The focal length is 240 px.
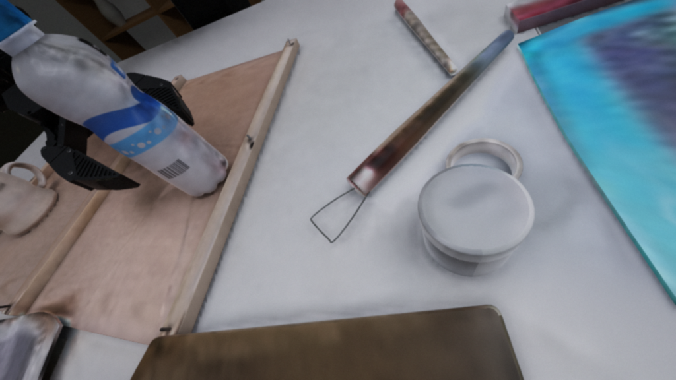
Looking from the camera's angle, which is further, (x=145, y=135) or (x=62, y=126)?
(x=62, y=126)

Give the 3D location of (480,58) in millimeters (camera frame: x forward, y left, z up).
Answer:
(241, -142, 131)

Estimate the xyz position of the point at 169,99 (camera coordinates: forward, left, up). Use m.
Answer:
(0.283, 0.196, 0.105)

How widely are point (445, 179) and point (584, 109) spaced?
0.496ft

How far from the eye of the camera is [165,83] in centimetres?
29.1

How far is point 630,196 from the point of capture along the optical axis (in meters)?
0.16

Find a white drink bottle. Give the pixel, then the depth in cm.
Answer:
(84, 88), 18.3 cm

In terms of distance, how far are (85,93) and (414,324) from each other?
0.28 metres

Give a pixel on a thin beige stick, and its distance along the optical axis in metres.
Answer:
(452,68), 0.262 metres

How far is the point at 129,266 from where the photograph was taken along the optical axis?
0.933 ft

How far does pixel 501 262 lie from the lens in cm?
14.3

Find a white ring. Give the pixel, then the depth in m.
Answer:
(508, 150), 0.189 m

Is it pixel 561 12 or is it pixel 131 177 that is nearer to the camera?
pixel 561 12

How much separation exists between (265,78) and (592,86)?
0.41 meters

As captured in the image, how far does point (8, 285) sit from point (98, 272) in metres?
0.19

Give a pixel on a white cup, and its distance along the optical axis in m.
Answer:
[25, 202], 0.404 m

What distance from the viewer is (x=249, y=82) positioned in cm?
42.4

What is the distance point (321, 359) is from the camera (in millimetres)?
149

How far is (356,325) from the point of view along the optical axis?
15.2 centimetres

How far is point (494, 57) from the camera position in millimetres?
246

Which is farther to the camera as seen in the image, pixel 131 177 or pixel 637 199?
pixel 131 177
